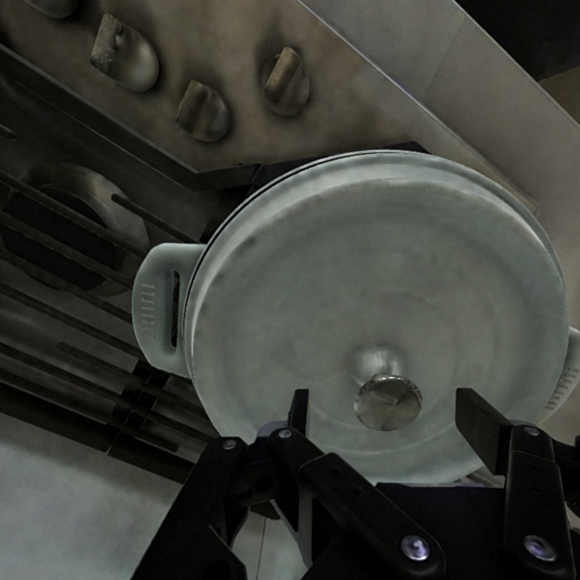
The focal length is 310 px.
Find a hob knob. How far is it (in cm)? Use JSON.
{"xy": [285, 69], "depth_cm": 22.8}
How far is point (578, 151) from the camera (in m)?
0.30
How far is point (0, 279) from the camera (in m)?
0.35
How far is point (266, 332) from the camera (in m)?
0.18
